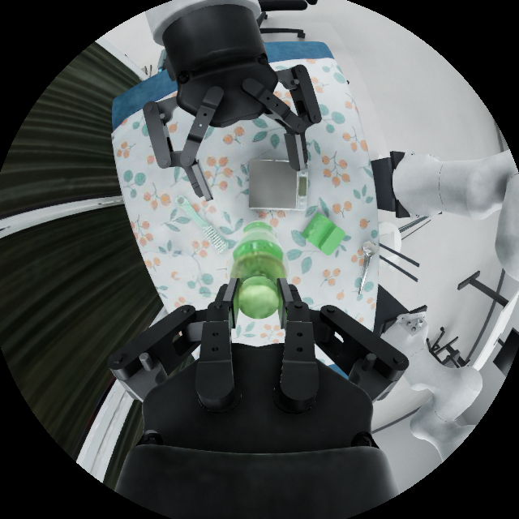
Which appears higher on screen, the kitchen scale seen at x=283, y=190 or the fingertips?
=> the kitchen scale seen at x=283, y=190
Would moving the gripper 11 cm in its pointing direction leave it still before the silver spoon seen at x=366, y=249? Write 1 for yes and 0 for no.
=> 1
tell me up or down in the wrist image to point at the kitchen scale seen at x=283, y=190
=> up
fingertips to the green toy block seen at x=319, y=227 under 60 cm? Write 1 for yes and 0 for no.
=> 1
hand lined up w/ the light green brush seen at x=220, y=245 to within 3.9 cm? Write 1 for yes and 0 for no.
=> 0
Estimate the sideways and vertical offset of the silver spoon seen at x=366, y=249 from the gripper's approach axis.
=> right 26.1 cm and down 4.0 cm
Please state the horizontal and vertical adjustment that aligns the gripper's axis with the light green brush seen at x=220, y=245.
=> left 8.0 cm and down 2.9 cm
